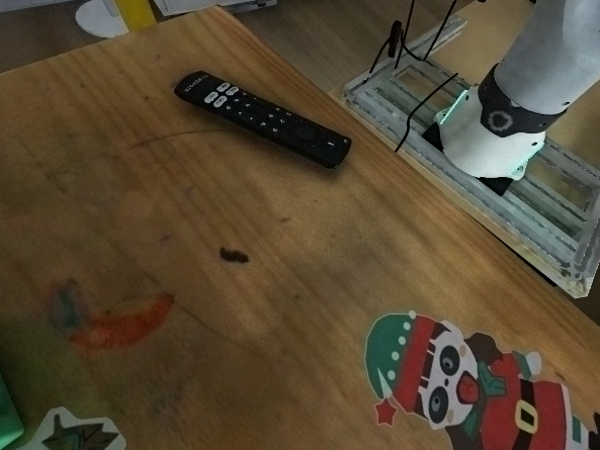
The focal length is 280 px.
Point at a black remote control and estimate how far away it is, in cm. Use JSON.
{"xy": [318, 143], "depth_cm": 23.7}
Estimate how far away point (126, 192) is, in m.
0.207
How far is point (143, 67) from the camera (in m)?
0.267
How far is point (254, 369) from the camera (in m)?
0.168
